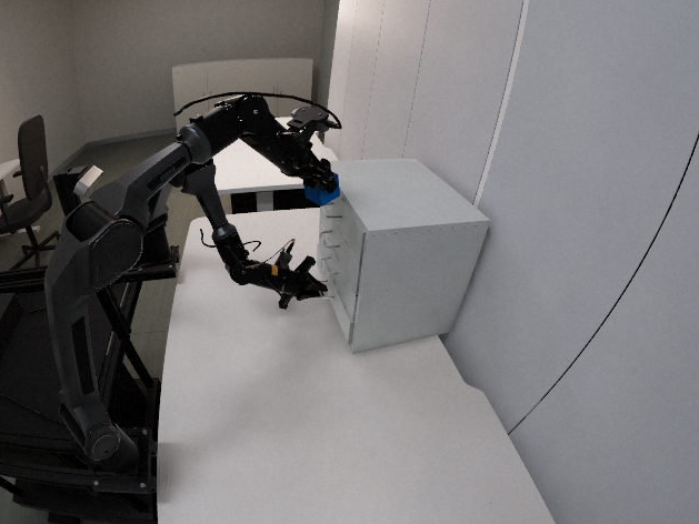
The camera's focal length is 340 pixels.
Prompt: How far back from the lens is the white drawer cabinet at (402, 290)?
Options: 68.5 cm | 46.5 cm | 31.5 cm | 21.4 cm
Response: 68.5 cm

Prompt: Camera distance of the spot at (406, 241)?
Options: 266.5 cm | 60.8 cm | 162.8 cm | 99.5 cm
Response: 60.8 cm

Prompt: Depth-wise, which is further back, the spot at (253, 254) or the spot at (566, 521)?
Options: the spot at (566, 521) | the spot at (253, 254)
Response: the spot at (253, 254)

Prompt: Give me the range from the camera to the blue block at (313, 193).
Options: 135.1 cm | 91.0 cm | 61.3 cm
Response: 61.3 cm

